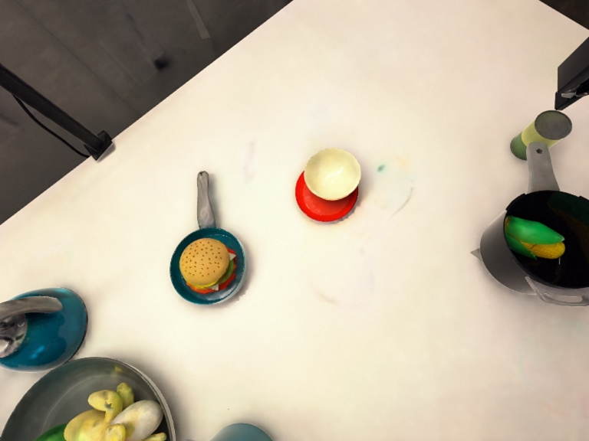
1. For the log: distance between the small can at (557, 125) and the spot at (122, 332)?
A: 52.1 inches
B: 26.5 inches
C: 6.8 inches
D: 13.4 inches
B: 26.5 inches
2. how far away is the spot at (491, 292) from the camera in this shot
A: 163.5 inches
B: 16.3 inches
C: 75.9 inches
D: 35.2 inches
B: 16.3 inches
3. Guess how far the spot at (25, 410) is from the lens.
A: 17.0 inches
B: 54.8 inches
C: 9.5 inches
D: 30.5 inches
A: 17.0 inches
4. How far away from the viewer does the blue kettle at (64, 315) sit?
A: 17.6 inches
B: 7.2 inches
C: 11.3 inches
A: 17.6 inches
5. From the camera's point of view, which is nearer: the small can at (557, 125) or the spot at (122, 332)?
A: the small can at (557, 125)
B: the spot at (122, 332)
A: the small can at (557, 125)
6. How far off is the blue kettle at (64, 315) from the spot at (472, 301)?
A: 10.4 inches
B: 22.5 inches
C: 48.5 inches
D: 104.5 inches
B: 22.5 inches
7. Looking at this photo, what's the depth of the toy hamburger at (216, 266)?
A: 16.2 inches
B: 25.9 inches
A: 16.2 inches
